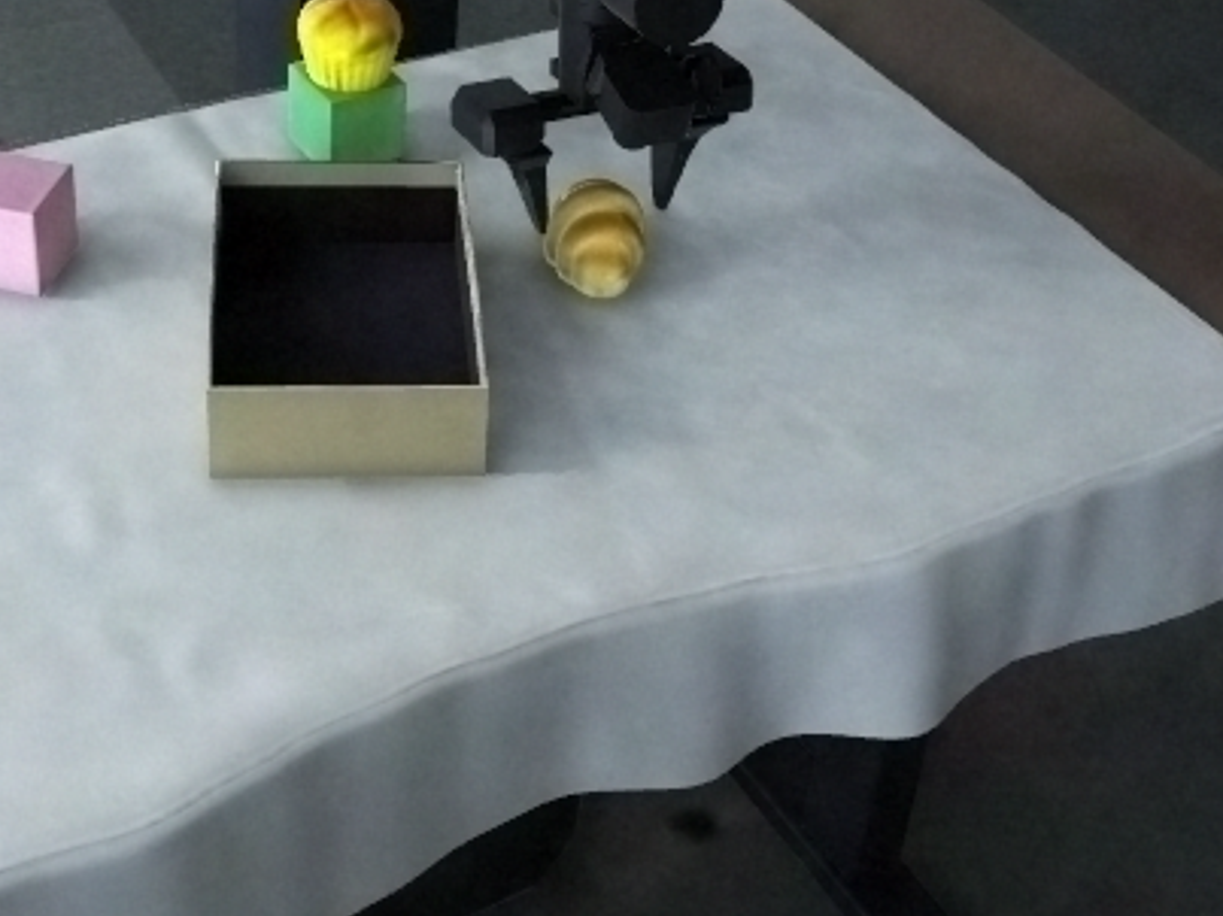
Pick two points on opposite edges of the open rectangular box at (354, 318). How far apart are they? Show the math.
Real size: about 16.8 cm
Edge pixels: (210, 318), (482, 318)
Size in the image = 482 - 210 = 272 px
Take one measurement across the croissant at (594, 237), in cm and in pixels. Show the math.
Real size: about 7.6 cm
Edge pixels: (594, 179), (594, 296)
Size in the image = 296 - 179 = 117 px
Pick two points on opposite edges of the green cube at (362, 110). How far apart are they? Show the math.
Real size: about 8.2 cm
Edge pixels: (289, 110), (405, 110)
Size in the image = 405 - 289 = 116 px
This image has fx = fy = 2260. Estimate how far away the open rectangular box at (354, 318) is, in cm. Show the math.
Depth = focal length * real size / size in the image = 2260 * 16.8 / 272 = 139.6 cm
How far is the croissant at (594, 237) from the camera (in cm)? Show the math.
Depth = focal length * real size / size in the image = 2260 * 7.6 / 117 = 146.8 cm
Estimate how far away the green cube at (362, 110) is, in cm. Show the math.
Depth = focal length * real size / size in the image = 2260 * 8.2 / 116 = 159.8 cm
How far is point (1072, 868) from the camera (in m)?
2.086
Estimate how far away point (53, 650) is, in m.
1.171
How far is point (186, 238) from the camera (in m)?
1.476
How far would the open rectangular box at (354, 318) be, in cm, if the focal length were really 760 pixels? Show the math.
Depth = focal length * real size / size in the image = 760 * 16.8 / 272 = 46.9 cm
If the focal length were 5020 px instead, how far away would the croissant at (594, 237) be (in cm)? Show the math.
Depth = focal length * real size / size in the image = 5020 * 7.6 / 117 = 326.1 cm
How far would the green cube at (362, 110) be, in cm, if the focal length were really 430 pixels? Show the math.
Depth = focal length * real size / size in the image = 430 * 8.2 / 116 = 30.4 cm
